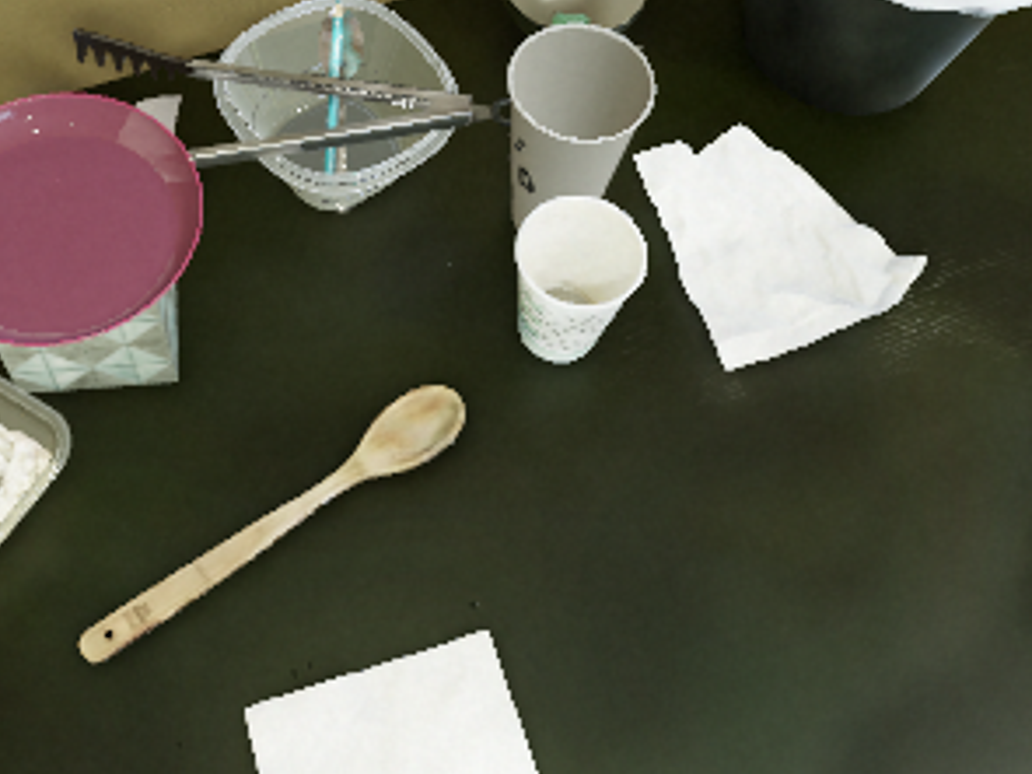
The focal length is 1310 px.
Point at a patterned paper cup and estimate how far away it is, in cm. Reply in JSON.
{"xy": [571, 267], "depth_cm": 96.7}
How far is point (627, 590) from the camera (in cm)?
88.9
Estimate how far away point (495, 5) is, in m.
1.12
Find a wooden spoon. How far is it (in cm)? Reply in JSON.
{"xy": [418, 432], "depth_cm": 92.4}
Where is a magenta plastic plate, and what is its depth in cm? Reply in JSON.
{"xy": [26, 222], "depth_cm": 84.4}
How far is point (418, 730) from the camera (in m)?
0.83
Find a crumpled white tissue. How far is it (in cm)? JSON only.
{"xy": [725, 225], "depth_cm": 102.7}
